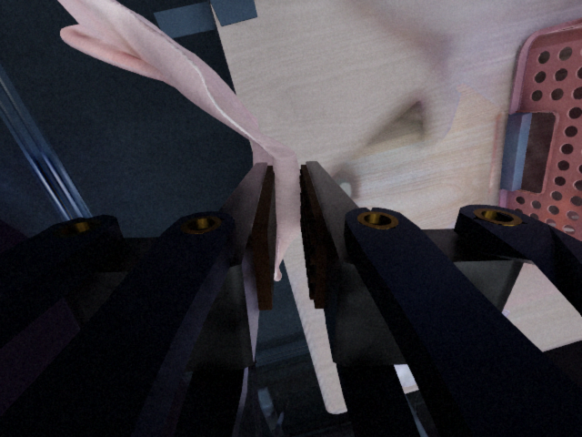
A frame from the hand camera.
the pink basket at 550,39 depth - 21.1 cm
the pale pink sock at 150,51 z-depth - 8.1 cm
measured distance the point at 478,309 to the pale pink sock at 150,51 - 10.5 cm
